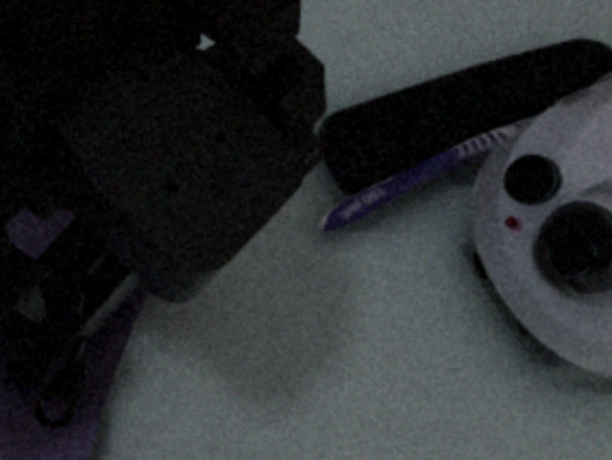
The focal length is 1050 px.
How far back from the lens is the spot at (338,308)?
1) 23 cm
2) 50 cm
2
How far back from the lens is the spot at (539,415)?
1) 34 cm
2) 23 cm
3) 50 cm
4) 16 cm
3
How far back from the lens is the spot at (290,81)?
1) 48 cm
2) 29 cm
2
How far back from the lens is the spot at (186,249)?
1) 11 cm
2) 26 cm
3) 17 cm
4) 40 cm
2
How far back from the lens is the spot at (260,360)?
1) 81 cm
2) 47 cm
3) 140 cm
2
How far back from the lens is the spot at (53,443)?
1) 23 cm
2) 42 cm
2
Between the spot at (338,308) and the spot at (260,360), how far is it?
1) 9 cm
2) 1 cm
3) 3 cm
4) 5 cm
4
